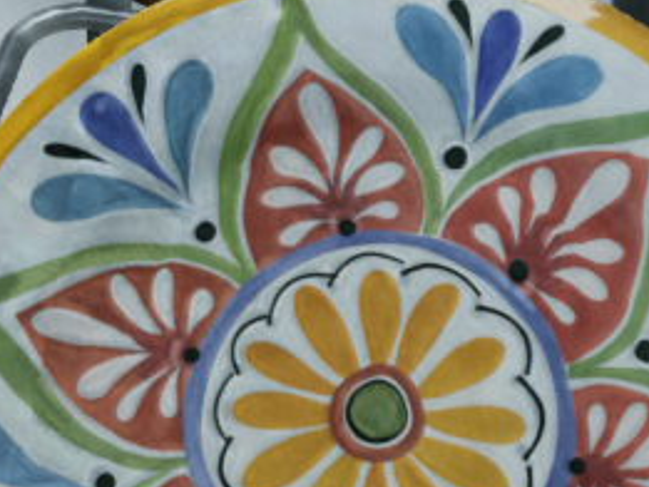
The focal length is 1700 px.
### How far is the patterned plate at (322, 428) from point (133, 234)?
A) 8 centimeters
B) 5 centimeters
A)

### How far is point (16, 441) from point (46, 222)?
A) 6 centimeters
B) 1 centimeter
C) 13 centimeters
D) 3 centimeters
A)

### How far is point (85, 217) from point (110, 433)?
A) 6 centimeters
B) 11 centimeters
A)

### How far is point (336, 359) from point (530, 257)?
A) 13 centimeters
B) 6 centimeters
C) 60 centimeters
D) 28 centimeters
B)

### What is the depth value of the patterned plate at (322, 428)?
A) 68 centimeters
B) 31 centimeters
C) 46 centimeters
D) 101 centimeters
C)

